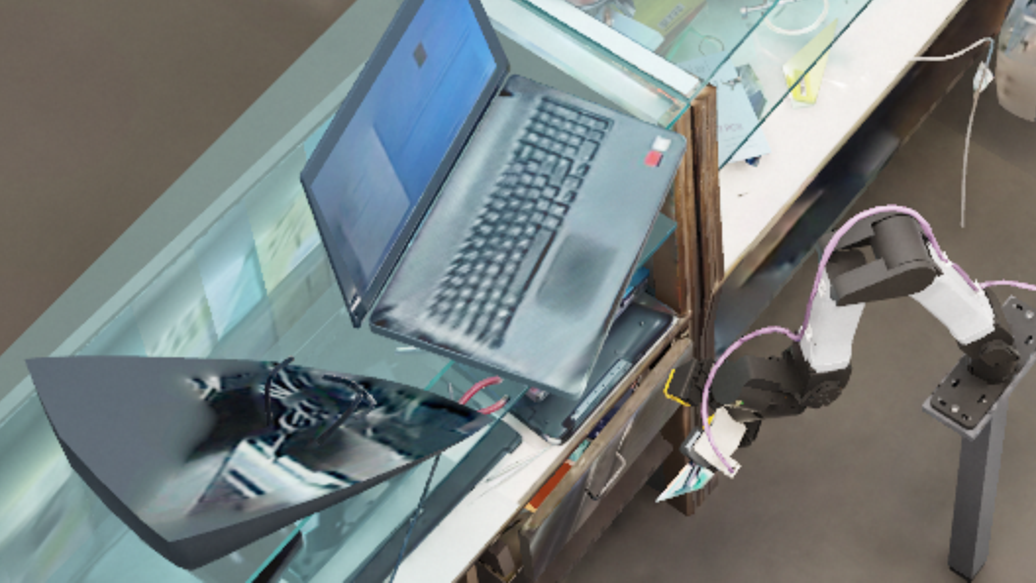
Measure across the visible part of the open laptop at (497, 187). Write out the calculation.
Actual size ≈ 41.3 cm
Edges: (345, 97), (635, 270)
Size in pixels = √((635 − 345)² + (270 − 97)²) = 338 px
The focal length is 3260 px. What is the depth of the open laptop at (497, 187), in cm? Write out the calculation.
Distance from the camera = focal length × actual size ÷ size in pixels = 3260 × 41.3 ÷ 338 = 398.3 cm
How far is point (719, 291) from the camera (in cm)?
442.4
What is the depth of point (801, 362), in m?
4.16
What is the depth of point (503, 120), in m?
3.98
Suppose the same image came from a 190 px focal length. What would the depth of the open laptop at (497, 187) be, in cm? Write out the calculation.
Distance from the camera = focal length × actual size ÷ size in pixels = 190 × 41.3 ÷ 338 = 23.2 cm
